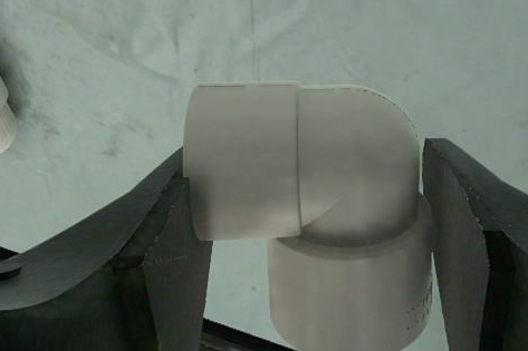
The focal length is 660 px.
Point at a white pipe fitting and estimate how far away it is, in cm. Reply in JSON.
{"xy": [363, 156], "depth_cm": 12.3}
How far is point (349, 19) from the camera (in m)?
0.243
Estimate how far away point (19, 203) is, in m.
0.363
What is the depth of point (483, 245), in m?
0.089
